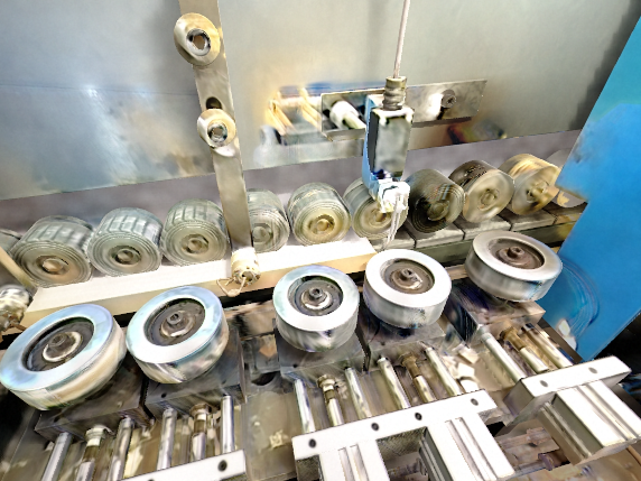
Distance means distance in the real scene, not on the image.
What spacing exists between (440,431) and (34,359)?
0.313m

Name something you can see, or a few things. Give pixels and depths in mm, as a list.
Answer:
- grey-green roller (61, 259): 248 mm

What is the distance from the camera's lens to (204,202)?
0.929 ft

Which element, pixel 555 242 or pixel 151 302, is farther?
pixel 555 242

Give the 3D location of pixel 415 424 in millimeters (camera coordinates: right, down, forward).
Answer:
(73, 143, 235)

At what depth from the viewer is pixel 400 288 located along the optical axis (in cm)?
27.0

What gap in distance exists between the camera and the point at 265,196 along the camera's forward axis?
286 millimetres

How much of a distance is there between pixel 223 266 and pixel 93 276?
0.125 meters

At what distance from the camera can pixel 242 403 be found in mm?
277

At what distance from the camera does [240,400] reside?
0.273 metres

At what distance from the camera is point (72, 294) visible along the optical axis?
9.95 inches

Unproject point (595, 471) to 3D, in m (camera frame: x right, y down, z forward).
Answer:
(0.324, 0.273, 0.374)

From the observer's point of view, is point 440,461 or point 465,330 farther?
point 465,330

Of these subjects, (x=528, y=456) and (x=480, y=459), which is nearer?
(x=480, y=459)

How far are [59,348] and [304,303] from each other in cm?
18.9

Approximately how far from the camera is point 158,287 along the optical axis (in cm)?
26.1

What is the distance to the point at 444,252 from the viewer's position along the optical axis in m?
0.373

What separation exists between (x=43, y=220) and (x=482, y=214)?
44.5cm
